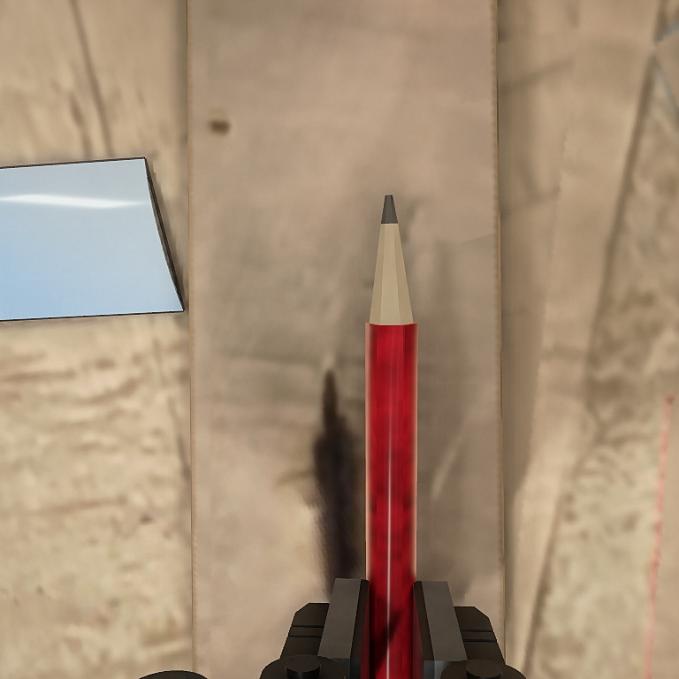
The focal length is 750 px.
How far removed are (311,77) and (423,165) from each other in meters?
0.029

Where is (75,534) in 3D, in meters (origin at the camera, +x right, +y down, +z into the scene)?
(-0.067, 0.049, 0.191)

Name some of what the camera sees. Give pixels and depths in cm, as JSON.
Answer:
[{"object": "long blue strip", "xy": [50, 264], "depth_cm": 17.6}, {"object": "red pencil", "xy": [388, 519], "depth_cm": 14.1}]

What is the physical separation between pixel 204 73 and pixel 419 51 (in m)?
0.044

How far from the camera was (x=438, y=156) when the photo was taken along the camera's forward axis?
0.499ft

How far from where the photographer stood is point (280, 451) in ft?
0.538

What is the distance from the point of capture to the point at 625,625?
0.588 feet

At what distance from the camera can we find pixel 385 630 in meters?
0.144

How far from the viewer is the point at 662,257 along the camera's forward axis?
16.7 centimetres

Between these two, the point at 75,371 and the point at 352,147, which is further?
the point at 75,371

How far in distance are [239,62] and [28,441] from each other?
4.18 inches

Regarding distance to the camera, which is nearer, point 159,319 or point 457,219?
point 457,219

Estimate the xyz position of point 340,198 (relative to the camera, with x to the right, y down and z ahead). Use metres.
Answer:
(0.000, -0.029, 0.155)

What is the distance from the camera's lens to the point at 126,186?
17.3 centimetres

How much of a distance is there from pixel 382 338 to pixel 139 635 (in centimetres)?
11.1

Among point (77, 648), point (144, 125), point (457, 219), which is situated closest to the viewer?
point (457, 219)

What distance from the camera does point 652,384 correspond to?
17.1 centimetres

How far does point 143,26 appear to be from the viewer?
17.2 cm
